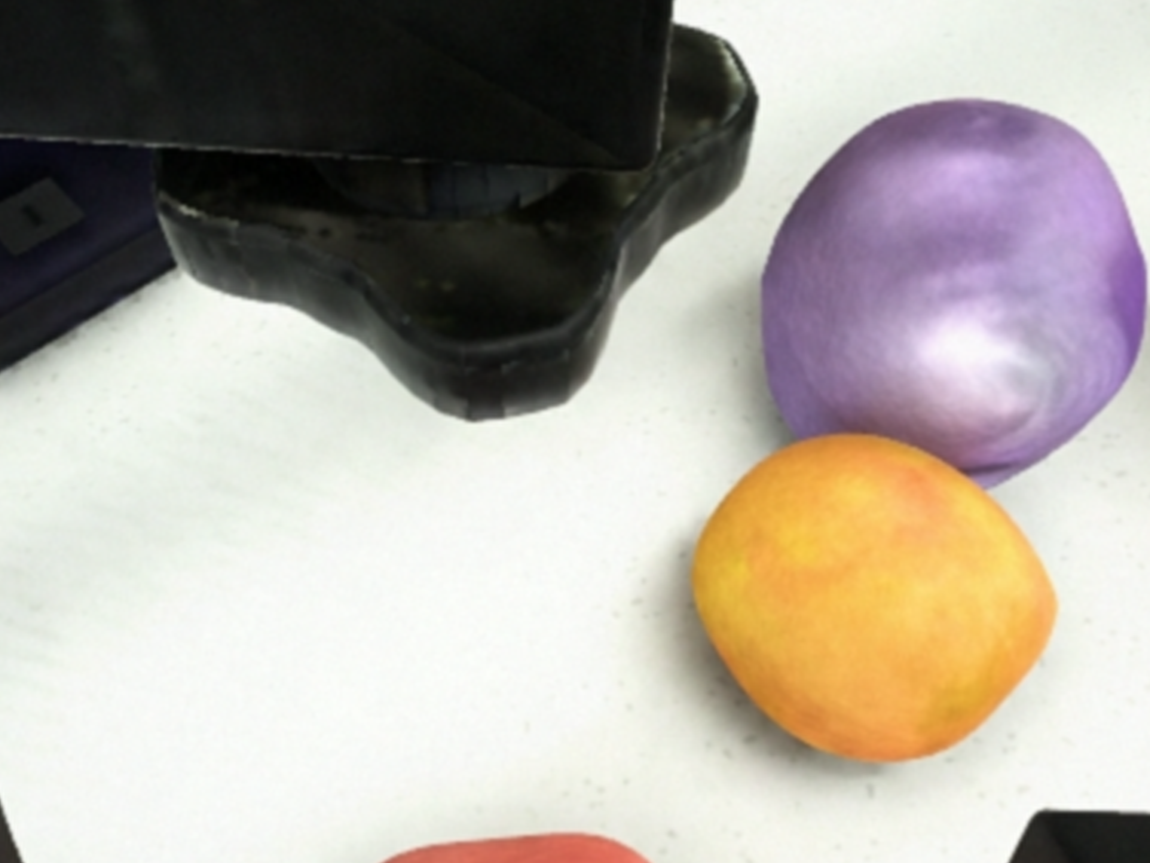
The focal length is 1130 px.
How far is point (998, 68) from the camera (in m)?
0.297
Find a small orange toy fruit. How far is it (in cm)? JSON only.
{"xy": [824, 567], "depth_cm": 17.1}
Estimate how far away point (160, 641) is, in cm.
21.2
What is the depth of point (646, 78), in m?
0.062
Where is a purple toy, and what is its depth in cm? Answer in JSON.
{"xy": [952, 264], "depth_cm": 17.9}
